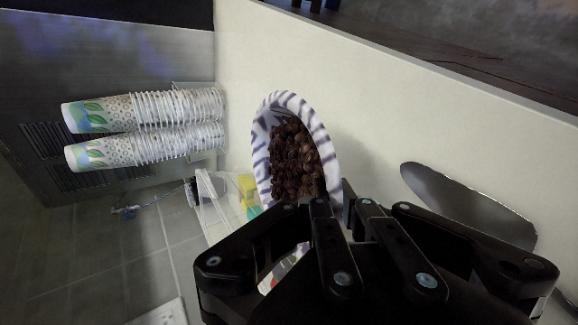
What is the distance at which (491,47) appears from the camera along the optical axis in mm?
748

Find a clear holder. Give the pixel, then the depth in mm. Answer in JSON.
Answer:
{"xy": [204, 115], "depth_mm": 540}

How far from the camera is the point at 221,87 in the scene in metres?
0.569

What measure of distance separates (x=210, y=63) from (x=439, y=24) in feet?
2.945

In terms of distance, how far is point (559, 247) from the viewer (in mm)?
134

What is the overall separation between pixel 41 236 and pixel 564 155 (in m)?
0.955

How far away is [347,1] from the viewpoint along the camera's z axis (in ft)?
3.818

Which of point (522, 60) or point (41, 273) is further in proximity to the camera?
point (522, 60)

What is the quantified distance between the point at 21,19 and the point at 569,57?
50.48 inches

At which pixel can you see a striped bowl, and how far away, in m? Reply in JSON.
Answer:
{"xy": [284, 104], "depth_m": 0.167}

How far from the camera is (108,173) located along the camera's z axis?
0.596 metres

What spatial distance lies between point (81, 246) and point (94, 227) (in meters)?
0.058

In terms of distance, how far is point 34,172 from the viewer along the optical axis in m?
0.503

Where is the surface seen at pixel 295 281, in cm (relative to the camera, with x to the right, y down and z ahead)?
(0.2, 4.0, 7.3)

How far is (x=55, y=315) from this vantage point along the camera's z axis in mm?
463

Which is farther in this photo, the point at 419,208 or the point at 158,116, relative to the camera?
the point at 158,116

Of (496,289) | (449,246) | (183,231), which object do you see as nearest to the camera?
(496,289)

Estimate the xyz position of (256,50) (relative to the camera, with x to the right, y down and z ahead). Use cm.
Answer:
(-5.6, -19.8, 38.1)

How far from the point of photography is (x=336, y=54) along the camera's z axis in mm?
242
